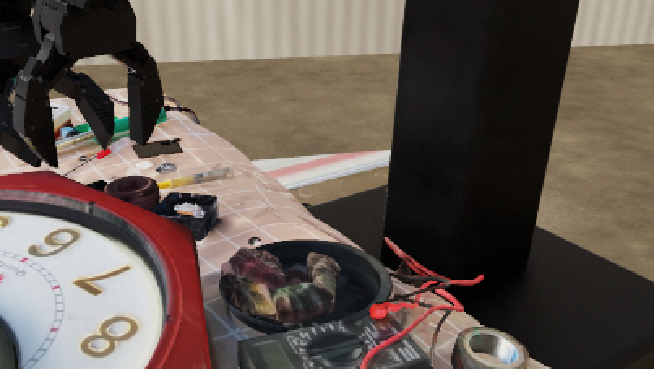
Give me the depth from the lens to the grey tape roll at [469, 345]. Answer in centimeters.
Maybe 59.0 centimetres.
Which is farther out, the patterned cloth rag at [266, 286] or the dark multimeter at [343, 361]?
Farther: the patterned cloth rag
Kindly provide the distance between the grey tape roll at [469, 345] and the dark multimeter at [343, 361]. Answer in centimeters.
Roughly 11.8 centimetres.
